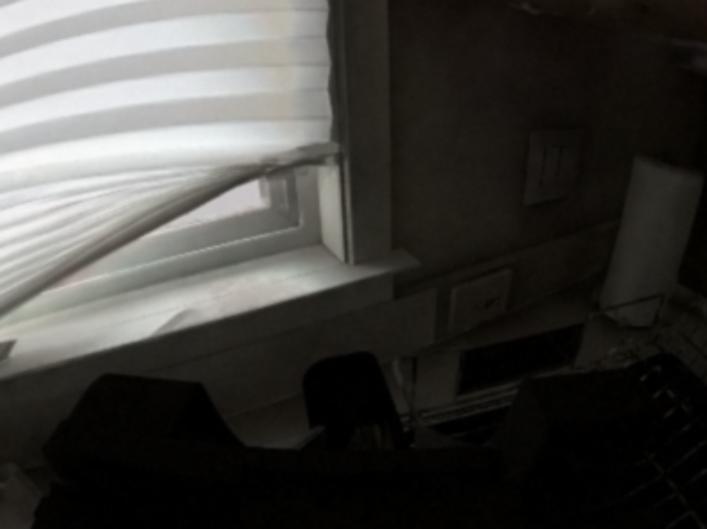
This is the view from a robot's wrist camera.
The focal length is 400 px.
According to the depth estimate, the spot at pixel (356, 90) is 38 cm from the camera.
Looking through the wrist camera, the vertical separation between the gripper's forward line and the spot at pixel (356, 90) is 12 cm up.
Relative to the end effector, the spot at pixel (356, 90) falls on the left.
